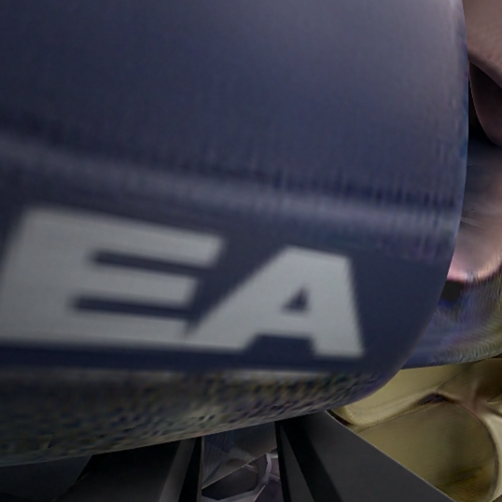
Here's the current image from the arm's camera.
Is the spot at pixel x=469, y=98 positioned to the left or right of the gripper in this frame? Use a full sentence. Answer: Measured against the claw, the spot at pixel x=469, y=98 lies right.
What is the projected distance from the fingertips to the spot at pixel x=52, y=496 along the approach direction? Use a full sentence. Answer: In the gripper's forward direction, the gap from the tips to the spot at pixel x=52, y=496 measures 0.042 m.
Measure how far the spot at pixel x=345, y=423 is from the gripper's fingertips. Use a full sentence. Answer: The spot at pixel x=345, y=423 is located 0.244 m from the end effector's fingertips.
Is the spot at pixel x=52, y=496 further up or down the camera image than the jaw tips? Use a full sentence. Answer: In the camera image, the spot at pixel x=52, y=496 appears further down.
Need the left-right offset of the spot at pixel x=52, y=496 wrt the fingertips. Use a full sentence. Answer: The side-to-side move that centers the gripper on the spot at pixel x=52, y=496 is 0.087 m left.
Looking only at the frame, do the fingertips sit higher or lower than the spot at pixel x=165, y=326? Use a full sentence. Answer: The fingertips are lower in the frame.
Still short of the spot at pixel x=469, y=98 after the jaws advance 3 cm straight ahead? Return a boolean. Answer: true
